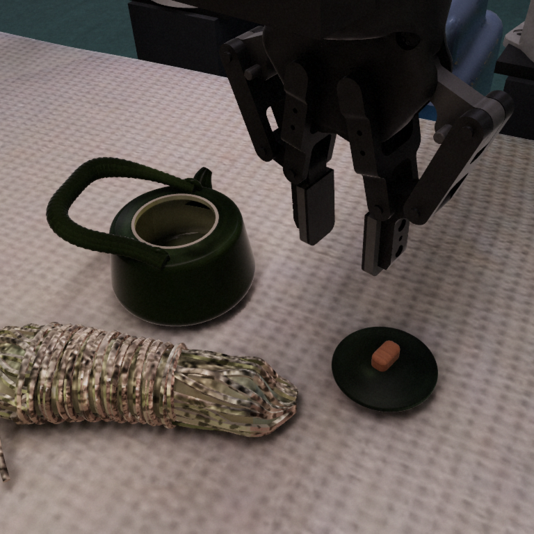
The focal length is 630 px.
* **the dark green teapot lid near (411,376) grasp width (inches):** 2.4
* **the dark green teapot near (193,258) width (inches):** 5.4
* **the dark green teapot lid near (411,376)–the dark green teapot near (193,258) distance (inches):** 5.7
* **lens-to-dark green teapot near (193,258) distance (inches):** 15.1
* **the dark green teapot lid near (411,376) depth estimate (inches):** 14.0
